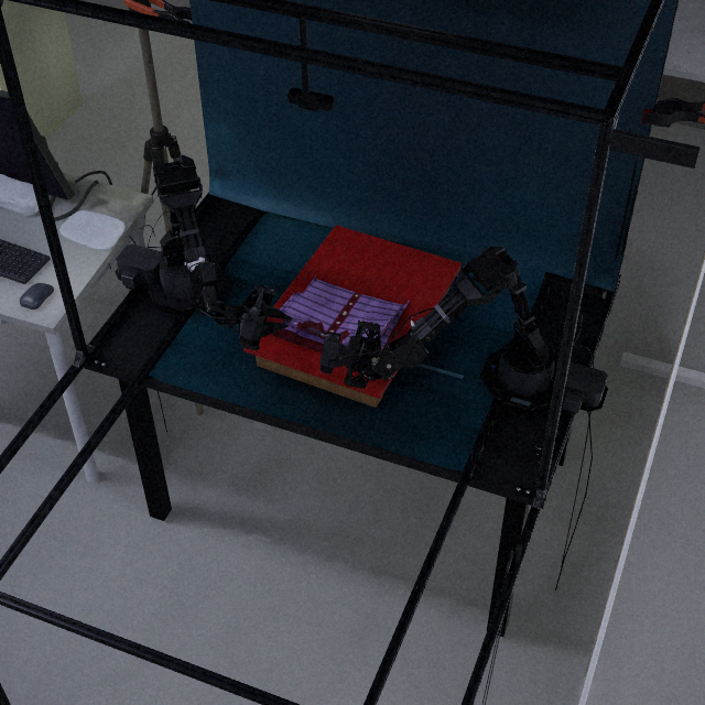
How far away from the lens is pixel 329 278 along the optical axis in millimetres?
2924

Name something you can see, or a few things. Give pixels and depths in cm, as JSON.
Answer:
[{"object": "computer keyboard", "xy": [11, 263], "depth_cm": 310.3}, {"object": "computer mouse", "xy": [38, 296], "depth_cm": 298.8}]

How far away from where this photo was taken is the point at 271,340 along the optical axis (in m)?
2.764

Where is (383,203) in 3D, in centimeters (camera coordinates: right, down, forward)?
(8.6, -40.9, 308.4)

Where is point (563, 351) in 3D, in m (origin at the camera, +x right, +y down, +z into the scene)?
(0.407, -0.001, 2.170)

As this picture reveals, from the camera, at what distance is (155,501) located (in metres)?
3.312

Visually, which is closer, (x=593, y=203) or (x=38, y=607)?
(x=593, y=203)

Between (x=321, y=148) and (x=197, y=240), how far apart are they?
57.8 cm

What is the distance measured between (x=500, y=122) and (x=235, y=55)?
28.32 inches

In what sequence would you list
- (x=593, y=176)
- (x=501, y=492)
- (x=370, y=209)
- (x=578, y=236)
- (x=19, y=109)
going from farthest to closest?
(x=370, y=209) → (x=578, y=236) → (x=501, y=492) → (x=19, y=109) → (x=593, y=176)

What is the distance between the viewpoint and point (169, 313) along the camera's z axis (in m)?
2.957

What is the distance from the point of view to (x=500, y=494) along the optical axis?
2561 millimetres

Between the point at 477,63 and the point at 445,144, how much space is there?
0.851ft

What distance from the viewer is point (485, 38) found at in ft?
8.624

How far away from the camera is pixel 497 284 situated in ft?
7.805

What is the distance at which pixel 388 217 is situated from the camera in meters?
3.110

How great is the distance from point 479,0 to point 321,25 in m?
0.420

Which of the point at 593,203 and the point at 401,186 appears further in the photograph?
the point at 401,186
